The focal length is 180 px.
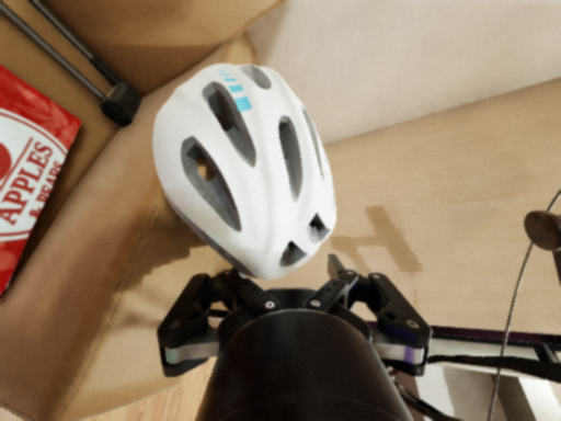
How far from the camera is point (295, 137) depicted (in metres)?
0.14

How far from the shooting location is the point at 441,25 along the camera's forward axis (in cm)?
48.3

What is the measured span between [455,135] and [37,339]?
982 millimetres

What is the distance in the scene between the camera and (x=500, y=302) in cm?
41.2

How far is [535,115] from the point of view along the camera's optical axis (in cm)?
54.9

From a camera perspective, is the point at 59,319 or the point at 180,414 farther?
the point at 180,414

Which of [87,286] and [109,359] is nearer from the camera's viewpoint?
[109,359]

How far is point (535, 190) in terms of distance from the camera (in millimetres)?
473

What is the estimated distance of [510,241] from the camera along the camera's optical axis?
0.45 meters

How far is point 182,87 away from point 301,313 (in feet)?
0.56

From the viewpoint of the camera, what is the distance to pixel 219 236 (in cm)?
12.3

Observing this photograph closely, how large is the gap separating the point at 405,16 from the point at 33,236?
88.1 cm

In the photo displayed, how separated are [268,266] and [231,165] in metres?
0.08

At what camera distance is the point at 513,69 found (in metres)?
0.56

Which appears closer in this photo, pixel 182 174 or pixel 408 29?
pixel 182 174

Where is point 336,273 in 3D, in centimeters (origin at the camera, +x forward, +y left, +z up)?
(16.2, -5.0, -5.5)

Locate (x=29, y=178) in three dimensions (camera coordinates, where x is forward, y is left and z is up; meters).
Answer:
(0.245, 0.334, 0.043)
